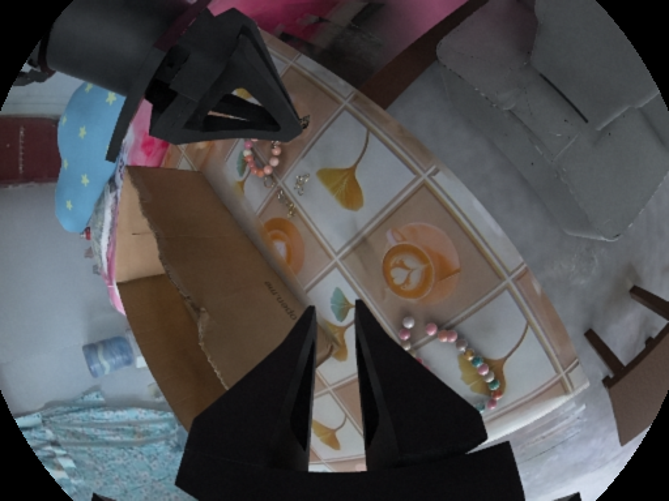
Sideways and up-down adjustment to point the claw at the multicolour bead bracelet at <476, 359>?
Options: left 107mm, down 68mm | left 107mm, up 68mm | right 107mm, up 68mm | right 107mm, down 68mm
right 107mm, down 68mm

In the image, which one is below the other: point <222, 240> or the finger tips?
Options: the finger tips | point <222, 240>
the finger tips

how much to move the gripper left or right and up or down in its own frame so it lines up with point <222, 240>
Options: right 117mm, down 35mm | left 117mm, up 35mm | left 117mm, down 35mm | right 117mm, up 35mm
left 117mm, down 35mm

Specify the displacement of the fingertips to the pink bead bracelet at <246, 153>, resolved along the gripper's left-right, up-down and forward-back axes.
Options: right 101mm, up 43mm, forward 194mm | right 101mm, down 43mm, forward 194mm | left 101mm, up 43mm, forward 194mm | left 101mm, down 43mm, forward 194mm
left 101mm, up 43mm, forward 194mm

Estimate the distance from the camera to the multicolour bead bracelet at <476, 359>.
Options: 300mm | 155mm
155mm

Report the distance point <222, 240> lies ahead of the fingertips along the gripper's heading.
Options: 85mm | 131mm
131mm

